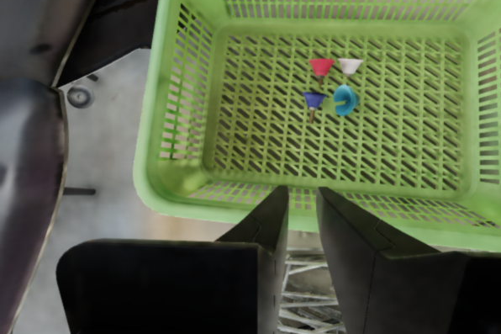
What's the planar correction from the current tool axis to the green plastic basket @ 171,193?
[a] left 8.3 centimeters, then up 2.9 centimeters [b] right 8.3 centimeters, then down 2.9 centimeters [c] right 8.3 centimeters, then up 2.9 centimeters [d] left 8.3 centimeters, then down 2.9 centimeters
d

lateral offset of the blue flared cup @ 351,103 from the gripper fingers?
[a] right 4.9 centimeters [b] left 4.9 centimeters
a

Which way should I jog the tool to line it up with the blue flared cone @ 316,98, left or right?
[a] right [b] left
a

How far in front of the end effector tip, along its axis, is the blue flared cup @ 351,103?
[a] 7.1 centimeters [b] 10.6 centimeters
b

